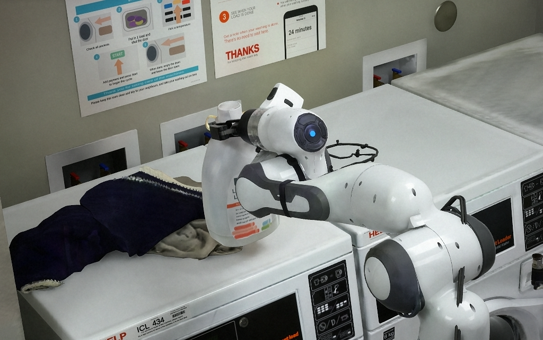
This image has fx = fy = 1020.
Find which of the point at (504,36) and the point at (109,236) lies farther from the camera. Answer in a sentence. The point at (504,36) is the farther one.
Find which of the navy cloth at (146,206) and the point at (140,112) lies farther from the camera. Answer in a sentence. The point at (140,112) is the farther one.
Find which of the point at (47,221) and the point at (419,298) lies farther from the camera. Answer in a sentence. The point at (47,221) is the farther one.
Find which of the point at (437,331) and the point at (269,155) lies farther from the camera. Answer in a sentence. The point at (269,155) is the farther one.
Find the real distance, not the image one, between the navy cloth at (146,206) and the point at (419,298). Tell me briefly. Just about 0.90 m.
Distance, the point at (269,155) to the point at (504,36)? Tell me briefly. About 1.87 m, straight-line.
